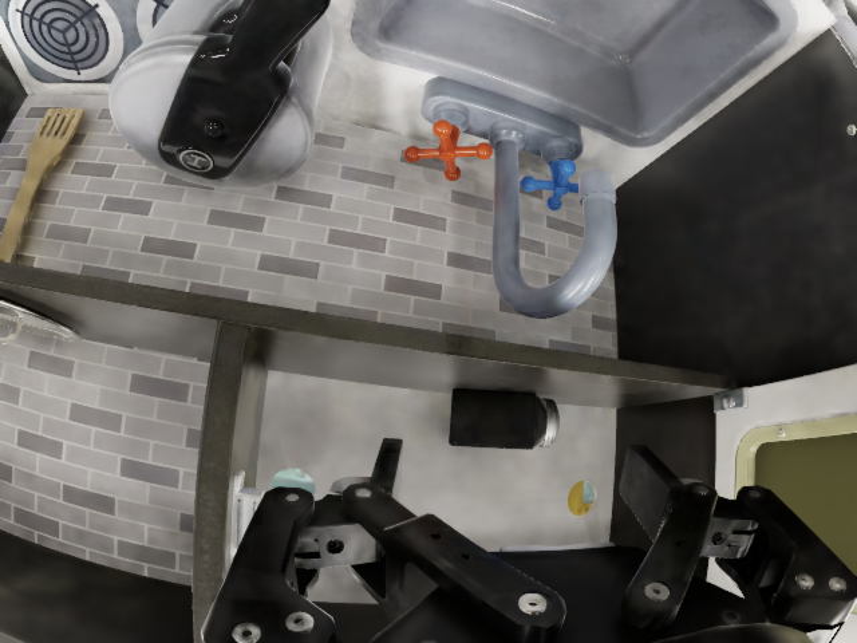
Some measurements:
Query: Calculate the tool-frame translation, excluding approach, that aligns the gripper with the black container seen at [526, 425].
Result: right: 2.1 cm, down: 2.0 cm
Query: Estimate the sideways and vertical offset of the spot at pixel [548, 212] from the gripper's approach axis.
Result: right: 6.3 cm, up: 12.1 cm
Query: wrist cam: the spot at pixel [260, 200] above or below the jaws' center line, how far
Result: up: 12.3 cm
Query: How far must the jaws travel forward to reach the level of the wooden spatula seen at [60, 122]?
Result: 8.8 cm
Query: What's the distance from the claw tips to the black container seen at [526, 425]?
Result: 8.6 cm
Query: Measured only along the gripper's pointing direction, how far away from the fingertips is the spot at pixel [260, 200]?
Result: 13.8 cm
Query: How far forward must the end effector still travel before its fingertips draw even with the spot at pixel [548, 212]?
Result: 22.6 cm
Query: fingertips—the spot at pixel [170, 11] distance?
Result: 28.6 cm
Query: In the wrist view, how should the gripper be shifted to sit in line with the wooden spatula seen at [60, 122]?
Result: left: 34.3 cm, up: 20.6 cm
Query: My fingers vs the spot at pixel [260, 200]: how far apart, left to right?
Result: left: 16.4 cm
